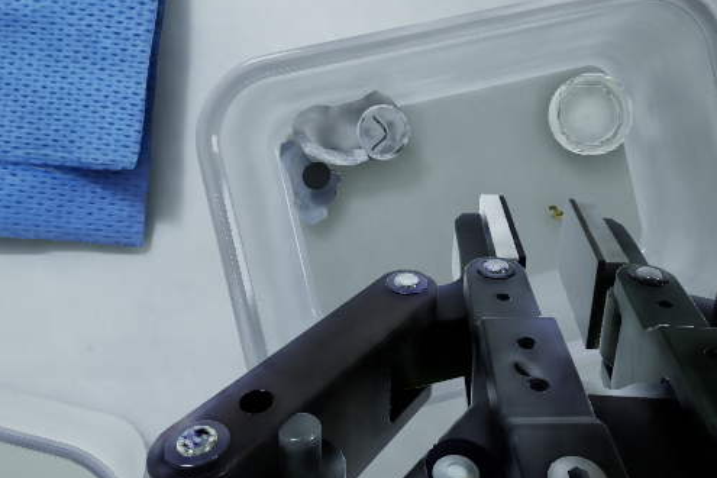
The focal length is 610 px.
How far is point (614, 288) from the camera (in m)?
0.121
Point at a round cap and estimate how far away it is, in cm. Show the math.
Location: (588, 125)
Edge pixels: (548, 113), (632, 113)
Apparent size = 632 − 548 = 84 px
True size ≈ 3.3 cm
Depth = focal length × true size ÷ apparent size = 610 × 3.3 ÷ 84 = 24.0 cm
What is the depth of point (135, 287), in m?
0.230
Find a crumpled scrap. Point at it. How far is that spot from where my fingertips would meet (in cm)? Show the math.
Where the fingertips would meet: at (530, 230), depth ≈ 16.5 cm
Crumpled scrap: at (381, 123), depth ≈ 22.5 cm
Ahead = object depth − fingertip depth = 22.5 − 16.5 = 6.0 cm
Right of the fingertips ≈ -4.4 cm
Down from the fingertips ≈ -3.4 cm
Straight-line distance = √(ahead² + right² + down²) = √(6.0² + (-4.4)² + (-3.4)²) = 8.2 cm
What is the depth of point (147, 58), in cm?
21.3
